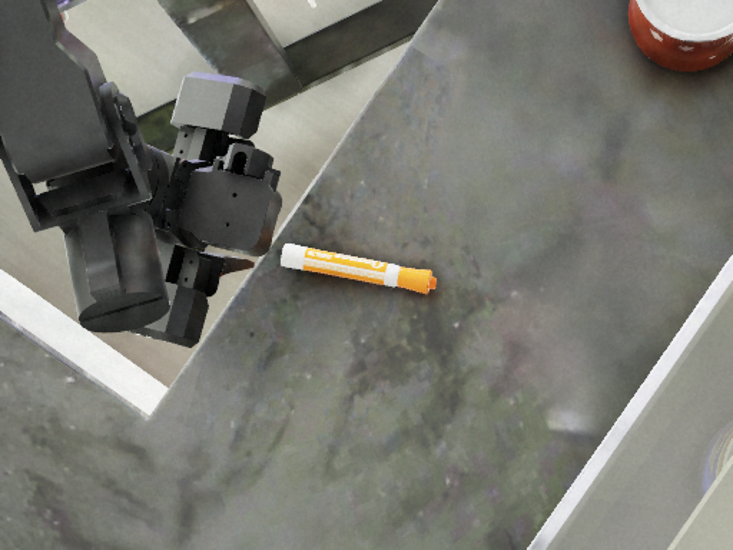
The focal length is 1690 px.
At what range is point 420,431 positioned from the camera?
1.281 meters

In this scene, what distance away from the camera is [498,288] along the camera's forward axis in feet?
4.226

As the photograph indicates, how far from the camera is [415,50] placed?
1.319 m

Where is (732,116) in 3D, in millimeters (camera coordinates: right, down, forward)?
(278, -120, 1286)

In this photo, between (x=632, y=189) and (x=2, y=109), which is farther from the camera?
(x=632, y=189)

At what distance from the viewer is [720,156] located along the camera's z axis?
1.283m

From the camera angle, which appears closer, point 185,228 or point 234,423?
point 185,228

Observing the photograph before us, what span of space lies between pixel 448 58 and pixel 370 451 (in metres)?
0.310

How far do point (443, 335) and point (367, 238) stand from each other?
9.5 centimetres

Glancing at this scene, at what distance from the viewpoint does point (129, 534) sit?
1.294 meters

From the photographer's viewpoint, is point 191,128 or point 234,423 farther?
point 234,423

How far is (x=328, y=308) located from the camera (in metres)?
1.300

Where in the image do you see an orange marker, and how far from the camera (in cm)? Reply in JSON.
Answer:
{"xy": [322, 265], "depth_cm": 128.8}

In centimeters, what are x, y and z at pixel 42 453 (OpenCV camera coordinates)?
(-25.1, 13.8, 131.0)

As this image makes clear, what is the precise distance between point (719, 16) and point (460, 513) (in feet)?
1.346

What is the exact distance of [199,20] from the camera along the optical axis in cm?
174.6

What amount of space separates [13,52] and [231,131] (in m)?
0.202

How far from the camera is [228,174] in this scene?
1111mm
